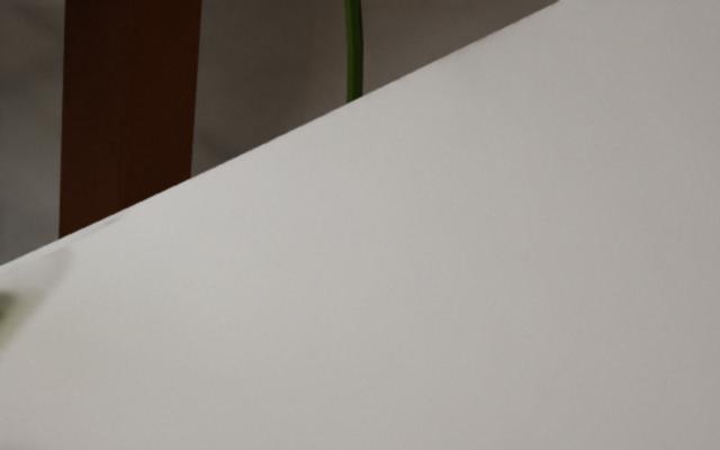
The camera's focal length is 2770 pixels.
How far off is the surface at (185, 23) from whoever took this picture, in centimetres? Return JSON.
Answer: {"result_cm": 109.2}
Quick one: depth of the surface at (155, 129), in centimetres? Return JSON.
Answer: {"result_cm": 111.5}
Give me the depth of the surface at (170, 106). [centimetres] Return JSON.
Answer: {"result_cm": 111.3}
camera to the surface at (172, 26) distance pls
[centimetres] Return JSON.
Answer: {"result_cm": 108.8}
